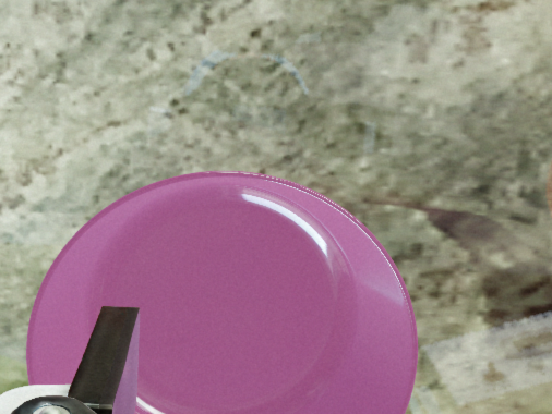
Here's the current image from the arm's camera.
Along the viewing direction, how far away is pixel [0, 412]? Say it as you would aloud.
one hundred eighteen millimetres
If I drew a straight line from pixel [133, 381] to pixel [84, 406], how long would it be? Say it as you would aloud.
thirty-eight millimetres
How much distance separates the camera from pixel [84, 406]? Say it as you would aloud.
one hundred twelve millimetres
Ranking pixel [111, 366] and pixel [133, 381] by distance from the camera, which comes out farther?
pixel [133, 381]
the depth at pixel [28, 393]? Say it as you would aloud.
one hundred twenty-four millimetres
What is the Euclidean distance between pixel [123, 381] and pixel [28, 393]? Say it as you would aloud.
fifteen millimetres
